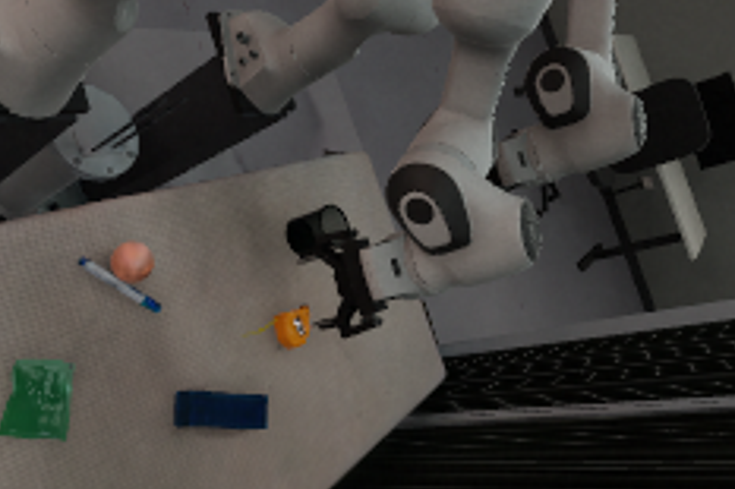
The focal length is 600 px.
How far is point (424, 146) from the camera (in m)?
0.666
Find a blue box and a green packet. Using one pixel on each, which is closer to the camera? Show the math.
Blue box: pixel (235, 405), depth ≈ 93.5 cm
Green packet: pixel (48, 408), depth ≈ 76.7 cm
Comparison: 76.7 < 93.5
Closer to the camera: green packet
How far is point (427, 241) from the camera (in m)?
0.660
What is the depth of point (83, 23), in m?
0.689
